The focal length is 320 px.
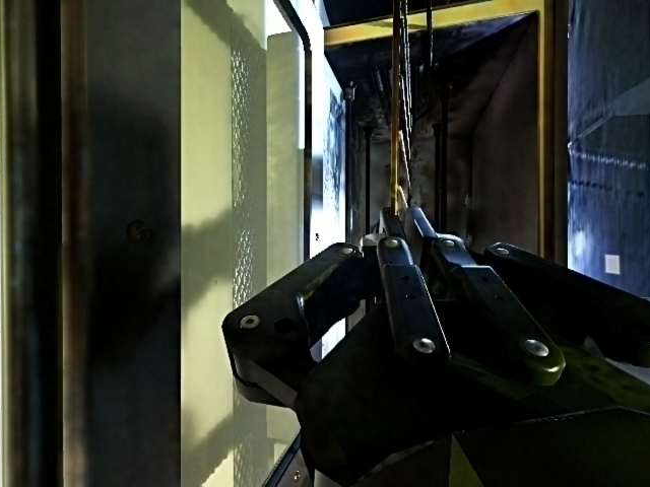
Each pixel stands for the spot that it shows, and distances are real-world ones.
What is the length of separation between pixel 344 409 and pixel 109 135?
0.09 meters

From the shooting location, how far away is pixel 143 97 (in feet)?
0.31

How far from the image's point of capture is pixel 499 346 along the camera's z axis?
76 millimetres

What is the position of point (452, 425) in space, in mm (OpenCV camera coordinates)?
(25, 36, 62)

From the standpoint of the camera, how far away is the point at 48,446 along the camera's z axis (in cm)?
10.7

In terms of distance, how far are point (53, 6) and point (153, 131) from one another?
58mm

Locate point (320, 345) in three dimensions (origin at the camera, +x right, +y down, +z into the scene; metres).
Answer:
(-0.003, 0.084, 0.260)

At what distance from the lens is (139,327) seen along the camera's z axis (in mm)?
95

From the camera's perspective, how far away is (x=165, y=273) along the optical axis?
0.10 meters

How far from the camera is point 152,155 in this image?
0.10m

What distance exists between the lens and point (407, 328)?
76 millimetres

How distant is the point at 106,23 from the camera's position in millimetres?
84

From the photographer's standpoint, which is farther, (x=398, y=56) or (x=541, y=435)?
(x=398, y=56)

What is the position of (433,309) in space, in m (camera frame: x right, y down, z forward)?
(0.029, 0.018, 0.082)

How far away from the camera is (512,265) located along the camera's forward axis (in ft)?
0.36

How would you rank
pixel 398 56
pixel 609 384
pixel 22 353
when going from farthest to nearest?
pixel 398 56 → pixel 22 353 → pixel 609 384

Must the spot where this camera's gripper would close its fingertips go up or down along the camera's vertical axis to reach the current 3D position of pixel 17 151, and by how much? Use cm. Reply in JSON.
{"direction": "up", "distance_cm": 1.9}

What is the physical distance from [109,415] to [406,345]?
81 millimetres

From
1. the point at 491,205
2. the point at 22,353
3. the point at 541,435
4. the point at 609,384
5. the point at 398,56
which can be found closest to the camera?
the point at 541,435

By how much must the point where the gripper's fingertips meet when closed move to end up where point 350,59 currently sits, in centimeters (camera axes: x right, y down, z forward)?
(-1.5, -15.6, 11.6)

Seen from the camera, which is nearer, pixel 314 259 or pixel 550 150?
pixel 314 259

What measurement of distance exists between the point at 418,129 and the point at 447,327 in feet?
1.40

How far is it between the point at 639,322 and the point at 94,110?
15.3cm

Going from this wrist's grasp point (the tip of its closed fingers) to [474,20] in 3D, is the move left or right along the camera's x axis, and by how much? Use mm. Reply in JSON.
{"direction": "right", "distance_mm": 73}

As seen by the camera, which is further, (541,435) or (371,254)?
(371,254)

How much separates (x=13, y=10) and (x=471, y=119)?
44.7 centimetres

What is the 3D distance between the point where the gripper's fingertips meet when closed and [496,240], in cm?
22.8
